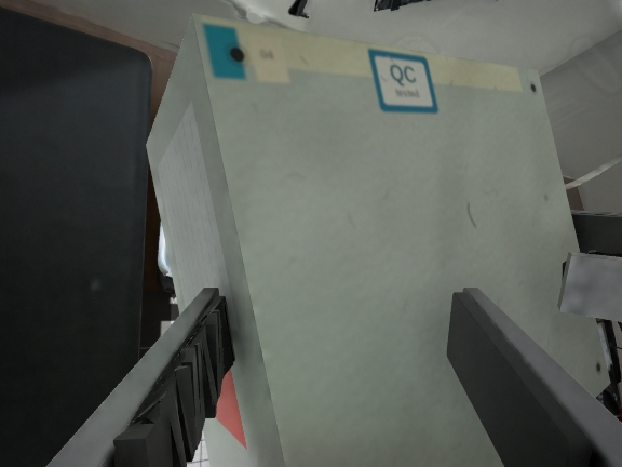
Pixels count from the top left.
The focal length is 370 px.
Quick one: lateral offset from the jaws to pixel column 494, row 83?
Right 64 millimetres
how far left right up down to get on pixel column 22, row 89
Left 193 millimetres, up 72 millimetres
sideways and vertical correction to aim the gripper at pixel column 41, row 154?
Left 179 millimetres, up 33 millimetres
